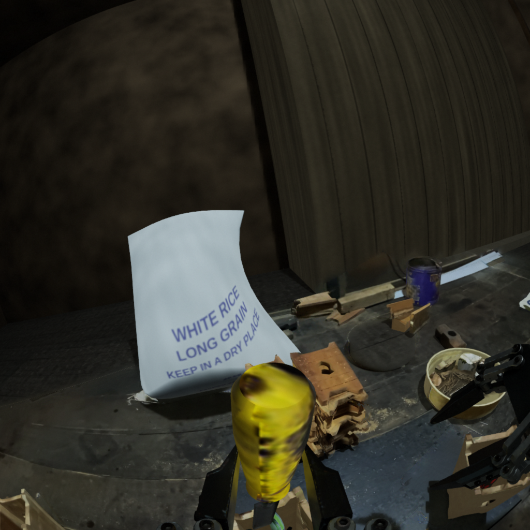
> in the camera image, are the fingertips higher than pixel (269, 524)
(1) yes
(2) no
1
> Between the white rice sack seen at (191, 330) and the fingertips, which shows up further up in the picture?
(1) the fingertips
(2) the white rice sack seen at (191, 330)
2
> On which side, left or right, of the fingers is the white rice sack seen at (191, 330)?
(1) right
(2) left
2
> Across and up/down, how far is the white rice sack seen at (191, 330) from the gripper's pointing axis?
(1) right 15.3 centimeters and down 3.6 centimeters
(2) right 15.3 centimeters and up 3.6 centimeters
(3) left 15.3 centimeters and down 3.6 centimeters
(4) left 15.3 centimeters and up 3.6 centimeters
3
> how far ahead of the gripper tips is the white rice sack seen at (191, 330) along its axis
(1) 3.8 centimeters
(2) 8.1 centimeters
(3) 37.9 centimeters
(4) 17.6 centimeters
3
